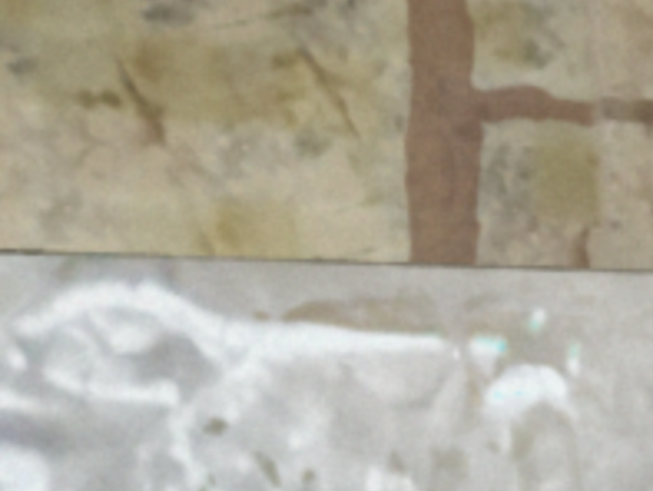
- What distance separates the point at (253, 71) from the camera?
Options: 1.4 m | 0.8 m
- 1.4 m
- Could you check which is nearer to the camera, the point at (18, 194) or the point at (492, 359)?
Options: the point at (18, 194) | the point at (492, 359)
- the point at (492, 359)
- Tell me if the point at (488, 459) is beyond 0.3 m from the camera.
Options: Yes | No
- Yes
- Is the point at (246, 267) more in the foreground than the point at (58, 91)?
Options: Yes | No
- Yes
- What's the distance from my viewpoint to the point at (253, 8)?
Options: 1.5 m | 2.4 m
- 1.5 m
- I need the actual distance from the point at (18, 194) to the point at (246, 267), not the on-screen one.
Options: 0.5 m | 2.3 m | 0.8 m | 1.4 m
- 0.8 m
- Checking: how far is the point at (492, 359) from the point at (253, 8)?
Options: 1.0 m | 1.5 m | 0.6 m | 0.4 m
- 1.0 m
